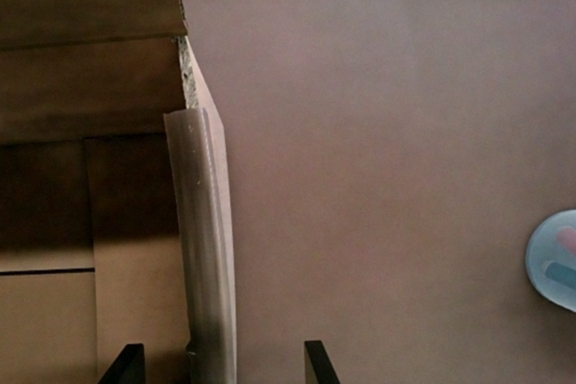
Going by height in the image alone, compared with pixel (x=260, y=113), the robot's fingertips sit lower.
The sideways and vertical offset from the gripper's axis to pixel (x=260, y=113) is 1.8 cm right and 12.9 cm up.
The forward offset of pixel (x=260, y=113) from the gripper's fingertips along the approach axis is 16.4 cm.
